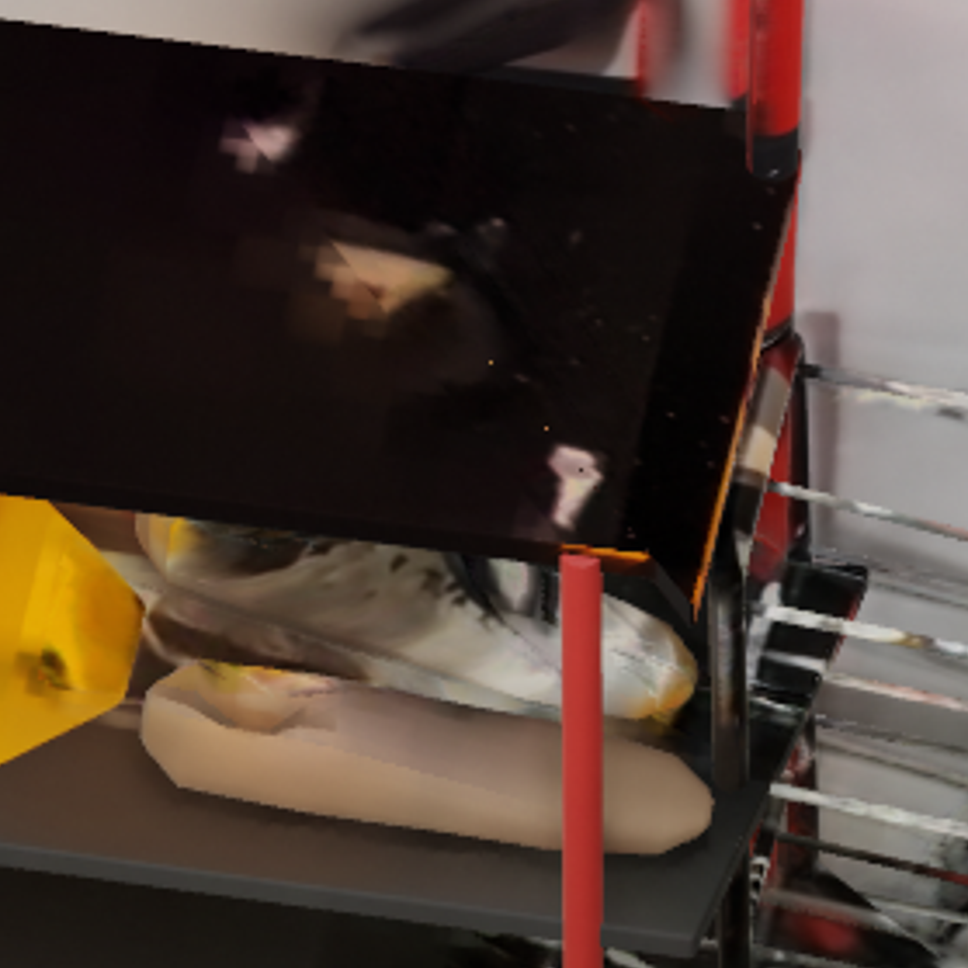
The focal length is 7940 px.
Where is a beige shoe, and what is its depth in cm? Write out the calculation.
Pixel: (331, 733)
Endpoints: (345, 818), (367, 683)
Size in the image = sqrt((367 - 345)**2 + (818 - 683)**2) = 137 px
True size ~ 7.7 cm
Distance = focal length * true size / size in the image = 7940 * 7.7 / 137 = 446.3 cm
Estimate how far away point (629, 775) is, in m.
4.334
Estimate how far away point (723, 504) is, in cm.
428.3
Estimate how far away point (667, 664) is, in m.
4.432
